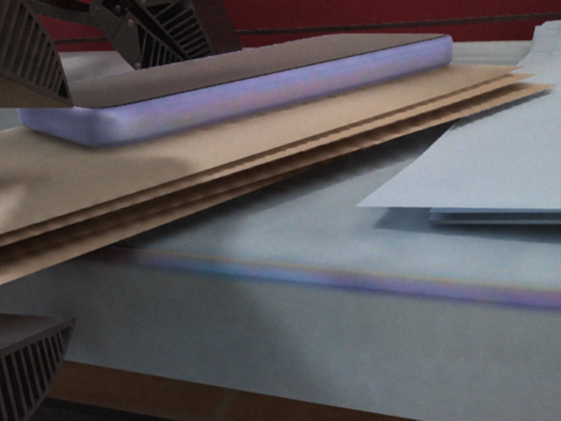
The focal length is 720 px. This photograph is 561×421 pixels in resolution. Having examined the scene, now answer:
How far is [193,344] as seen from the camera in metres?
0.19

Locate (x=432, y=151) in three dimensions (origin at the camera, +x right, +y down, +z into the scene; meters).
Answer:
(0.047, -0.018, 0.225)

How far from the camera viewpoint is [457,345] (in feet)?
0.52

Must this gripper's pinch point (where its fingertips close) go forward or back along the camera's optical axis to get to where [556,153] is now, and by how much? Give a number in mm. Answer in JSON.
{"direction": "forward", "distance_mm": 20}

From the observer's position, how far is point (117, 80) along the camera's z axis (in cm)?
26.5

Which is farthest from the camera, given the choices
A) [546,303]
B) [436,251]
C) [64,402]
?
[64,402]

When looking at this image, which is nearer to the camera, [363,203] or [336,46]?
[363,203]

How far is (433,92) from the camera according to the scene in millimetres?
251

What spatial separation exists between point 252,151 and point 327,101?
6.3cm

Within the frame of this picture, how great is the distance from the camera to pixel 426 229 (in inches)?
7.09

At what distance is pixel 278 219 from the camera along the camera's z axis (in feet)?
0.63

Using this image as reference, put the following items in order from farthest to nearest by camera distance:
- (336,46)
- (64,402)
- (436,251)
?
(64,402)
(336,46)
(436,251)

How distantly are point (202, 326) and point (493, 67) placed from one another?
0.555 ft

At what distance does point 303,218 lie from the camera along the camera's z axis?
7.57 inches

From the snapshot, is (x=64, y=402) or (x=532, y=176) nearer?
(x=532, y=176)

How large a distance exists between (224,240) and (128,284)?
28mm

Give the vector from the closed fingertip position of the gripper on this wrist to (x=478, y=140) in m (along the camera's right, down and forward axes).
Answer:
(0.126, -0.022, 0.045)

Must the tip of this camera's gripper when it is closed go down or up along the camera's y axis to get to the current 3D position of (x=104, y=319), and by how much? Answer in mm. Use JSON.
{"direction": "down", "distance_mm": 29}

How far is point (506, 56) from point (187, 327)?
29.9 cm

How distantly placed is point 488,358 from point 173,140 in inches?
4.32

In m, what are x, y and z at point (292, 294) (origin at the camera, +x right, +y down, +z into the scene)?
(0.003, 0.019, 0.167)

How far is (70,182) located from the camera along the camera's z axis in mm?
180

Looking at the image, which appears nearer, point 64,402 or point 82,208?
point 82,208

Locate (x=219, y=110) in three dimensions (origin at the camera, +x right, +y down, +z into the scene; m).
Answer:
(-0.019, -0.031, 0.227)

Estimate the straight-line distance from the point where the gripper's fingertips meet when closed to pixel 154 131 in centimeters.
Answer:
4.7

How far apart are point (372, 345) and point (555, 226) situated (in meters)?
0.05

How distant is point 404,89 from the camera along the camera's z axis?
0.26 m
